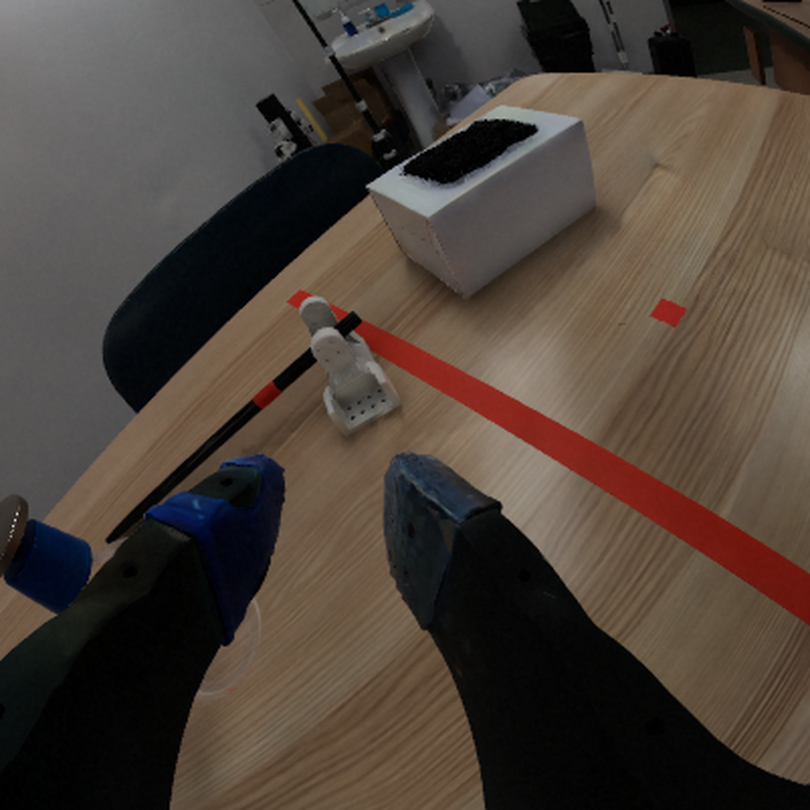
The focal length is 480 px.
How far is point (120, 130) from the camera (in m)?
1.108
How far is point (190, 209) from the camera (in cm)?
134.1
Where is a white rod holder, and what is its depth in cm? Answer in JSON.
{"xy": [346, 407], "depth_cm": 33.6}
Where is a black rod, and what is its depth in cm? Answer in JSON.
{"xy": [285, 380], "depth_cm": 34.7}
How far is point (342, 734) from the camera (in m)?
0.198
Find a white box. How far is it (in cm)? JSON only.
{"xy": [435, 229], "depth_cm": 30.3}
